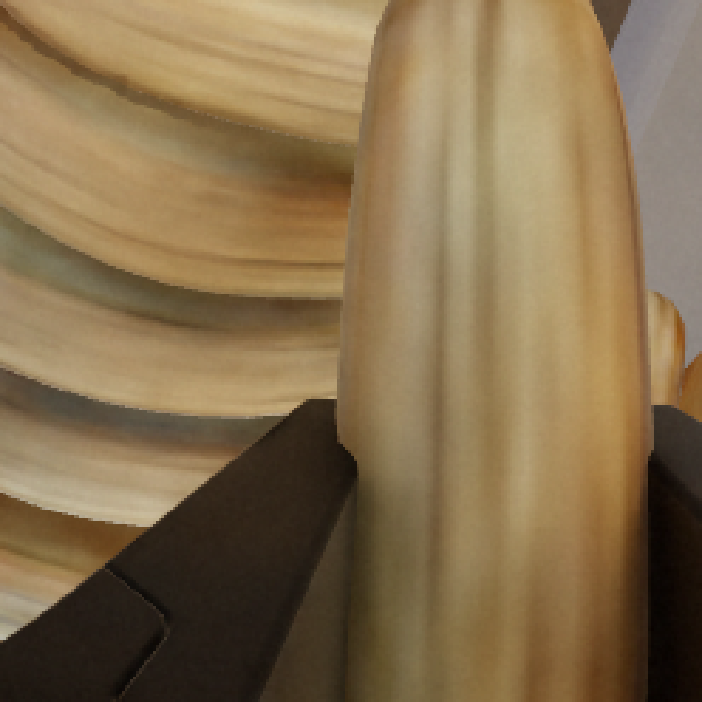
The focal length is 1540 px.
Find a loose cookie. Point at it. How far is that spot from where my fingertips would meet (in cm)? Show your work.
Where the fingertips would meet: pixel (478, 471), depth ≈ 11.4 cm
Loose cookie: pixel (493, 72), depth ≈ 10.7 cm
Ahead = object depth - fingertip depth = 10.7 - 11.4 = -0.7 cm
Right of the fingertips ≈ 0.1 cm
Down from the fingertips ≈ -2.9 cm
Straight-line distance = √(ahead² + right² + down²) = √((-0.7)² + 0.1² + (-2.9)²) = 3.0 cm
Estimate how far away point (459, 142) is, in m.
0.102
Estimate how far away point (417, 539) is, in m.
0.093
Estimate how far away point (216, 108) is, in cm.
20.3
